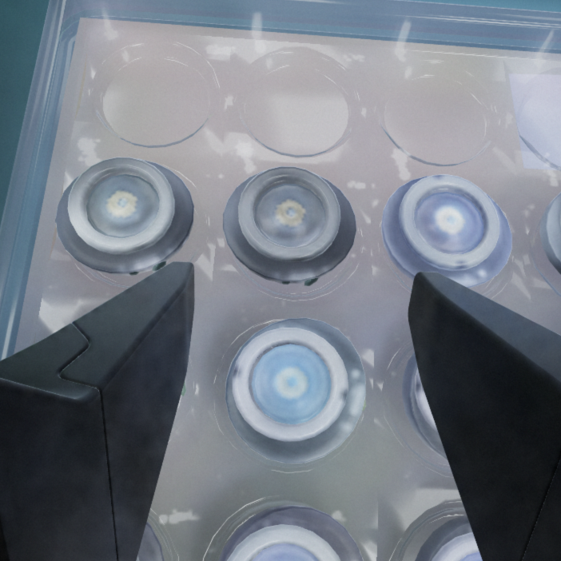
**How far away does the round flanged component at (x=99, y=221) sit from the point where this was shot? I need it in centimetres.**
16.7 cm

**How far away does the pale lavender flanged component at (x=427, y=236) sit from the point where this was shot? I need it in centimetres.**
17.2 cm

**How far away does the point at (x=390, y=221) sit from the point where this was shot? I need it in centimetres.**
17.4 cm

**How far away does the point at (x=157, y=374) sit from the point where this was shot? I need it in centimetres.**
8.4 cm

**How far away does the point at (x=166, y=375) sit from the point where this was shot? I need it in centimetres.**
9.0 cm

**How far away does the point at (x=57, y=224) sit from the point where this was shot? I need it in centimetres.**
16.7 cm

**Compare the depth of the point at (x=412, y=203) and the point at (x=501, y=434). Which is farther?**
the point at (x=412, y=203)

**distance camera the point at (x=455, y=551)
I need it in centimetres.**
14.2 cm

